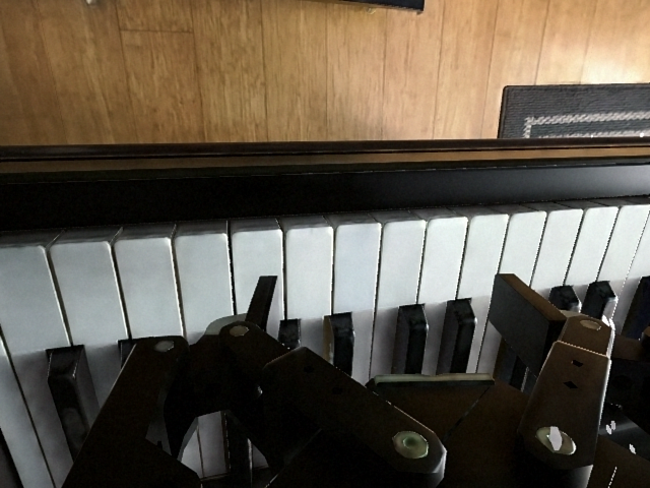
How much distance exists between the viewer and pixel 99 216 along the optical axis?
175 mm

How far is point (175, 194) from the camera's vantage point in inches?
7.05

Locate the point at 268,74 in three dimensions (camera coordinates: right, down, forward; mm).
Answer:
(-122, -366, 845)

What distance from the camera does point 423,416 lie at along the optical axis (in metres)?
0.082

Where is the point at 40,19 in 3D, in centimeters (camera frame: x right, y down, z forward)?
(-52.7, -41.4, 72.3)

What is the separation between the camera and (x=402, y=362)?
0.697ft

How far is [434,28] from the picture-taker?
896 millimetres

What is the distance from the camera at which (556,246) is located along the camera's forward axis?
0.219m

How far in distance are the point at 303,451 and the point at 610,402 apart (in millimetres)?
93

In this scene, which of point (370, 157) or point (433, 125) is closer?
point (370, 157)

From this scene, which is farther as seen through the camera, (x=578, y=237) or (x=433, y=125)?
(x=433, y=125)

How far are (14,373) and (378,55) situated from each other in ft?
2.953

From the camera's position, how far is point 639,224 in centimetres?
22.7

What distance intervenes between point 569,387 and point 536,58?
1.131 m

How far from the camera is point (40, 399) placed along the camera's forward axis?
0.585 ft

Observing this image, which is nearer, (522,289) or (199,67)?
(522,289)

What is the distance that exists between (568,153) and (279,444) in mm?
247

